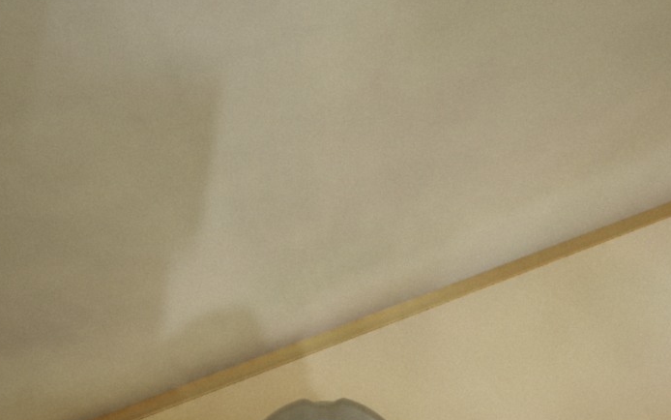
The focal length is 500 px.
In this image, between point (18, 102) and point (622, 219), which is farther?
point (622, 219)

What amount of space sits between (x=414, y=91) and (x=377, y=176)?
0.075 feet

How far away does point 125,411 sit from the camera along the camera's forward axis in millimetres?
170

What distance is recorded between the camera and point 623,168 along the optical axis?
14.9cm

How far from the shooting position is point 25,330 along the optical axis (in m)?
0.098

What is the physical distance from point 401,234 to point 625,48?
62 millimetres

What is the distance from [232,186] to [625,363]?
163 mm

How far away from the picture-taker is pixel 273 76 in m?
0.065

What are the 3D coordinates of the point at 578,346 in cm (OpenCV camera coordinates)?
(8.7, 4.9, 18.1)

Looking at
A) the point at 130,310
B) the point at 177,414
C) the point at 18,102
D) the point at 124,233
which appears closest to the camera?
the point at 18,102

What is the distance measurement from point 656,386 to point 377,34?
17.3 centimetres

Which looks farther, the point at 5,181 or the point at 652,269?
the point at 652,269

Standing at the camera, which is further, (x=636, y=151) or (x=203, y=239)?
(x=636, y=151)

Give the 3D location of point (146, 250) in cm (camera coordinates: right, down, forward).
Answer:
(-3.4, 0.7, 8.9)

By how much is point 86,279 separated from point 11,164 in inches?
1.37

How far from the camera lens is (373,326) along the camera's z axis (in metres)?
0.183

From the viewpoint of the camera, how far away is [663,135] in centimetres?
13.7

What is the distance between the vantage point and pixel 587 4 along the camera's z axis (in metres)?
0.076

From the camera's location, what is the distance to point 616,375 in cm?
17.6

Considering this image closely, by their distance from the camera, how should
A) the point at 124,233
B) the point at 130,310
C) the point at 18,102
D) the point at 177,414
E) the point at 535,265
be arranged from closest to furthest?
the point at 18,102, the point at 124,233, the point at 130,310, the point at 177,414, the point at 535,265

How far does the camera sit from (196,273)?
104 mm

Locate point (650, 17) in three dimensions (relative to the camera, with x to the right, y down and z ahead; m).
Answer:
(0.053, -0.032, 0.086)

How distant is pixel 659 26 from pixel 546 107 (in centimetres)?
2.2
